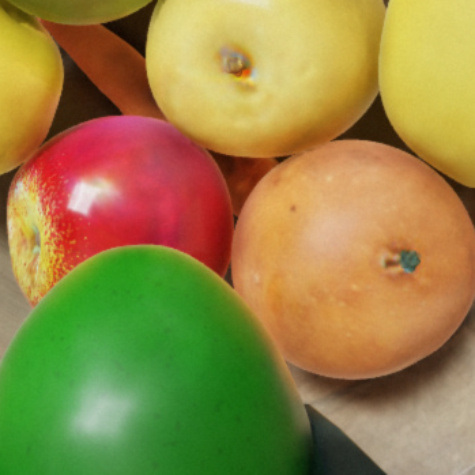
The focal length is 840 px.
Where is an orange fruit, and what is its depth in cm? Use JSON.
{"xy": [323, 253], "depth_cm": 23.9}
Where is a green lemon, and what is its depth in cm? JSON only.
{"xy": [180, 453], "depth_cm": 13.8}
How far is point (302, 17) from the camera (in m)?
0.244
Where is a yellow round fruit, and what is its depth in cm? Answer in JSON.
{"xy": [287, 0], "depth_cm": 24.4}
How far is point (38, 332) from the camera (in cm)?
15.5
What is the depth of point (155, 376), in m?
0.142
